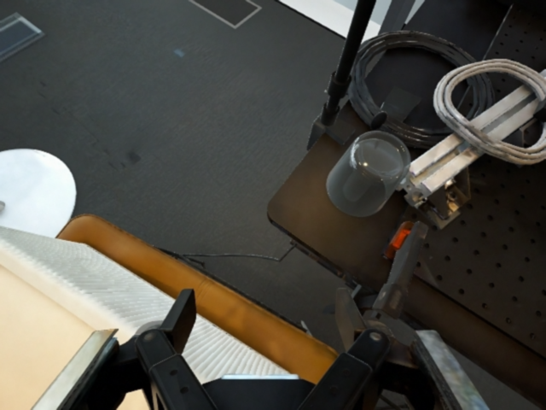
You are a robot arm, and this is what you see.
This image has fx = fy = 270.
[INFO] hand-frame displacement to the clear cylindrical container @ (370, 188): 102 mm to the right, 47 mm up, 106 mm forward
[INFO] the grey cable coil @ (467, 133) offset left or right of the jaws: 221 mm to the right
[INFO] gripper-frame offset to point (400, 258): 136 mm to the right, 25 mm down, 97 mm forward
